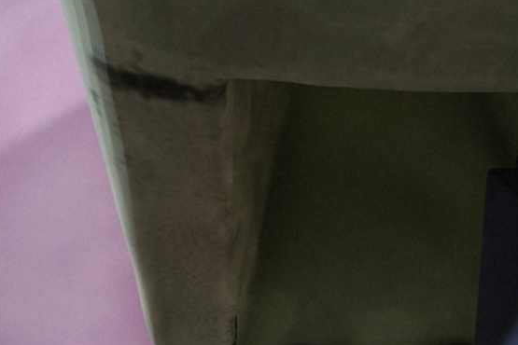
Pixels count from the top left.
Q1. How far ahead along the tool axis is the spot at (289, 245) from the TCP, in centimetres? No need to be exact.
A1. 5 cm ahead.

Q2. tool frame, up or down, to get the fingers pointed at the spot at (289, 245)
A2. You'd move down.

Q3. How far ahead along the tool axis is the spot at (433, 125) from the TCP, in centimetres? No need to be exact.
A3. 7 cm ahead.

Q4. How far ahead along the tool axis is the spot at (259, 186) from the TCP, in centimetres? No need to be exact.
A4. 4 cm ahead.

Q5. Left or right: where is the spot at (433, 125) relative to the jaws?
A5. Right, no doubt.

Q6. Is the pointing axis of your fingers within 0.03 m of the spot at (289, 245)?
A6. yes

